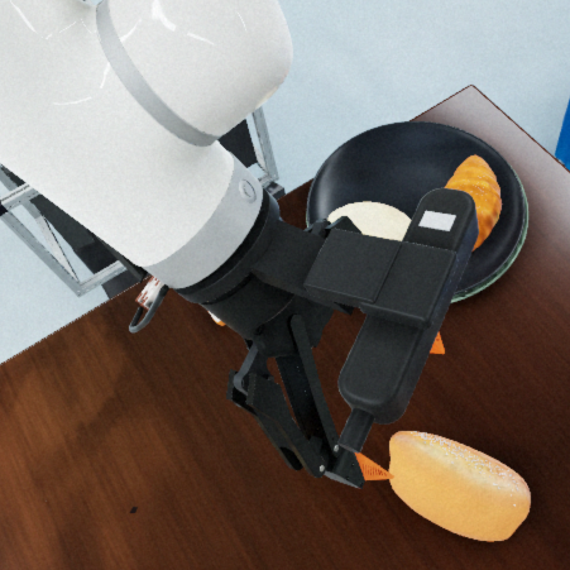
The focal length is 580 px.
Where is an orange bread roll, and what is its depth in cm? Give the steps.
Location: (455, 496)
Edges: (390, 458), (525, 518)
Size in pixels = sqrt((525 - 390)^2 + (518 - 458)^2) = 148 px
Real size: about 13.3 cm
Distance from the camera = focal length * real size / size in pixels = 580 * 13.3 / 148 = 52.1 cm
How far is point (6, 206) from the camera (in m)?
1.045
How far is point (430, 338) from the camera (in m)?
0.299
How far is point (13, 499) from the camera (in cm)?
62.4
